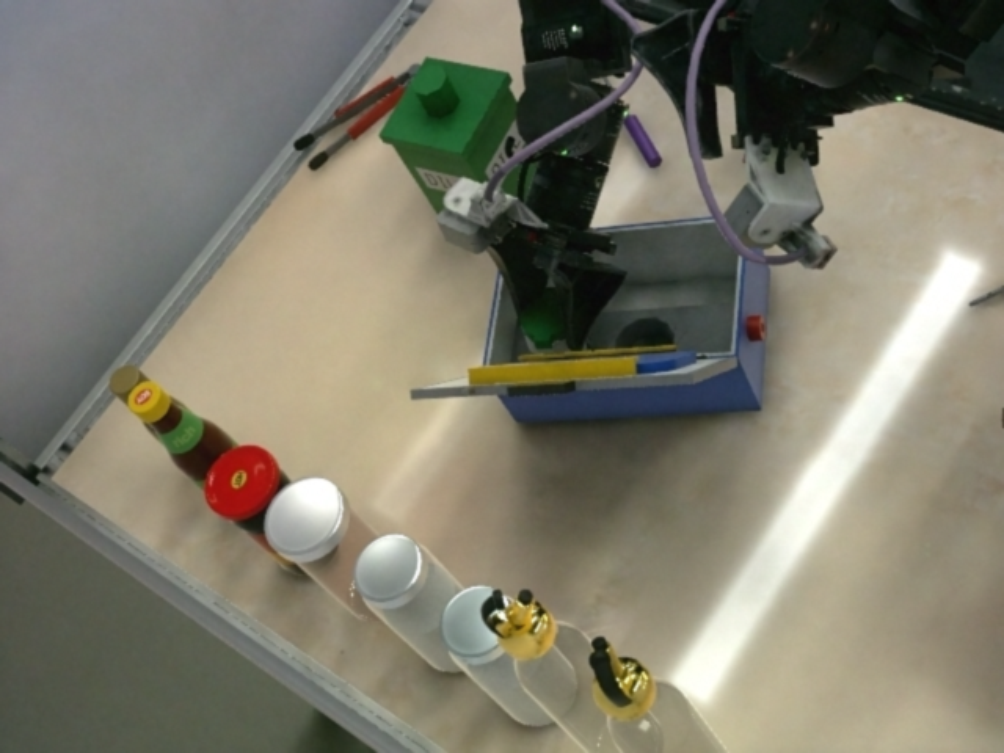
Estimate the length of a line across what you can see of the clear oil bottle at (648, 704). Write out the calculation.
Actual size ~ 5.2 cm
Edges: (610, 734), (674, 685)
Apparent size = sqrt((674 - 610)**2 + (734 - 685)**2) = 81 px
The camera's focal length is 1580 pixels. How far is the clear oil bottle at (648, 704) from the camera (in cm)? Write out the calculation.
Distance = focal length * actual size / apparent size = 1580 * 5.2 / 81 = 101.4 cm
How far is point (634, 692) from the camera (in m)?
0.959
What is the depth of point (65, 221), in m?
1.563
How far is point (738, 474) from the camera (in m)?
1.300
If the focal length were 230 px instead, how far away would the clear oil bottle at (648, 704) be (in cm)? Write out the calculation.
Distance = focal length * actual size / apparent size = 230 * 5.2 / 81 = 14.8 cm
